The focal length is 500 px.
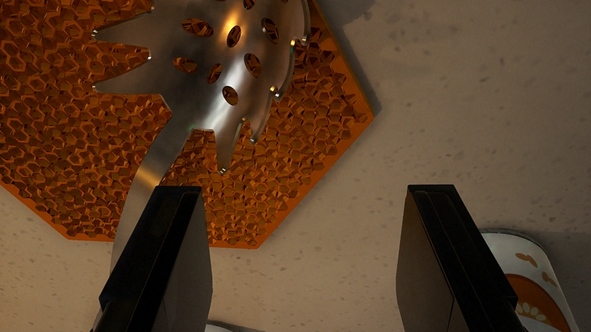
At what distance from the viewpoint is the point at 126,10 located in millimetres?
172

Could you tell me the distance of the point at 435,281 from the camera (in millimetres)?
60

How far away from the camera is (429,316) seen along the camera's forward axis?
0.063 metres

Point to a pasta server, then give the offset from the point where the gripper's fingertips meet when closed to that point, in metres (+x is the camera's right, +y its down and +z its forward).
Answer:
[162, 22], offset (-0.046, -0.060, 0.085)

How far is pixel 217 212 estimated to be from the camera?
23.9cm

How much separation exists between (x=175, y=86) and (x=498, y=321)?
0.150m

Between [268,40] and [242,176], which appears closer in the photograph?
[268,40]

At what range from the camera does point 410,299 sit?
0.073 metres

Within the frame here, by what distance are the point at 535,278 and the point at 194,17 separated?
0.184 metres

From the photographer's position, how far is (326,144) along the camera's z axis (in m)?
0.210

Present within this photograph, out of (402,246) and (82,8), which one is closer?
(402,246)

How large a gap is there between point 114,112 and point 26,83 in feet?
0.111

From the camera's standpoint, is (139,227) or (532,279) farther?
(532,279)

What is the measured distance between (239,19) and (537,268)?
0.575ft

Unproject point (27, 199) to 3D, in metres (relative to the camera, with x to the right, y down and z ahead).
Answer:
(-0.127, 0.016, 0.235)

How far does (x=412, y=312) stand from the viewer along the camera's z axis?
0.072m

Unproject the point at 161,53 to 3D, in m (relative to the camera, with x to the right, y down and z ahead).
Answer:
(-0.046, -0.039, 0.172)

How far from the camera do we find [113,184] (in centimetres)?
22.9
